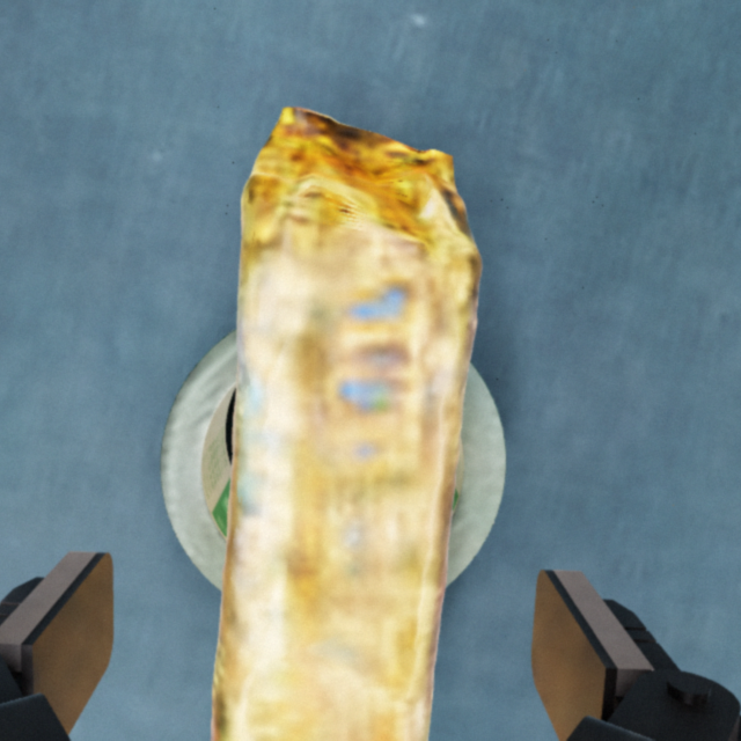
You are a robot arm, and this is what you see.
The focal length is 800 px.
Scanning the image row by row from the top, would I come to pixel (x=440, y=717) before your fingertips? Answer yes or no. No
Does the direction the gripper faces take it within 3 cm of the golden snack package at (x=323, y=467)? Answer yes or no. Yes
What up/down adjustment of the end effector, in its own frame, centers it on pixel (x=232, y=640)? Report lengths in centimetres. 2.7 cm down
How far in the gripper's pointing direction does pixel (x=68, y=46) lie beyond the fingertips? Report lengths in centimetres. 12.5 cm
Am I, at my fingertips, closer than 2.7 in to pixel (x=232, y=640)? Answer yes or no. Yes
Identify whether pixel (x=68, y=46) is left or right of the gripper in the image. Left
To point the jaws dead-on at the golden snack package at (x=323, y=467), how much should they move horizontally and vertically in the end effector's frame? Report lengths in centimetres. 0.1 cm to the left, then 1.7 cm up
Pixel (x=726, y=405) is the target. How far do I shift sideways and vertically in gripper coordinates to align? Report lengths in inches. 5.2 in to the right, then 0.5 in up
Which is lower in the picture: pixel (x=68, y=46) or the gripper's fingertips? The gripper's fingertips
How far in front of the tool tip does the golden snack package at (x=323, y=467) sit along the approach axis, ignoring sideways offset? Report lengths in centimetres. 3.3 cm
